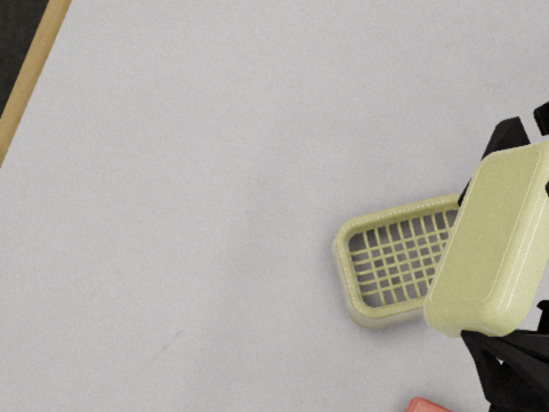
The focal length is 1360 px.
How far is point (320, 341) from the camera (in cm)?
109.9
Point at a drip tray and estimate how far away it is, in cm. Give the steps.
Position in the image: (482, 289)
Opposite edges: (467, 329), (539, 141)
Apparent size = sqrt((539 - 467)**2 + (329 - 141)**2) = 201 px
True size ~ 11.8 cm
Depth = focal length * true size / apparent size = 1360 * 11.8 / 201 = 79.8 cm
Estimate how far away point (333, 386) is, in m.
1.09
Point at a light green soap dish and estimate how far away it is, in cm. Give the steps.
Position in the image: (342, 256)
Opposite edges: (391, 207), (420, 317)
Apparent size = sqrt((420 - 391)**2 + (317 - 207)**2) = 114 px
True size ~ 9.2 cm
Depth = focal length * true size / apparent size = 1360 * 9.2 / 114 = 109.8 cm
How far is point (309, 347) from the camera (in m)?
1.10
